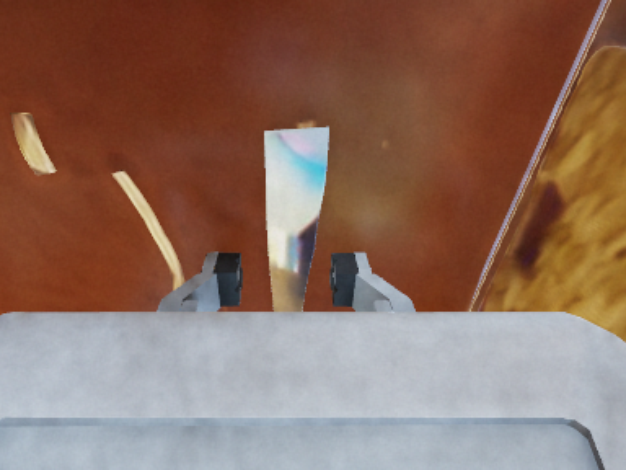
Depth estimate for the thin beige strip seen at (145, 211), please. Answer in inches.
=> Around 6.4 inches.
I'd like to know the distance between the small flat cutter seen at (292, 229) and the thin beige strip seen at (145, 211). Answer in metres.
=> Around 0.062 metres.
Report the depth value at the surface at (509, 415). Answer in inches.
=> Around 4.0 inches.
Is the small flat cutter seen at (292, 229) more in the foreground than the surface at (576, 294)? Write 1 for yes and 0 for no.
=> 1
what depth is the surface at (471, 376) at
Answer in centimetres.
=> Around 11.0 centimetres.
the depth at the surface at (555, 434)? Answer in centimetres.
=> Around 10.0 centimetres.
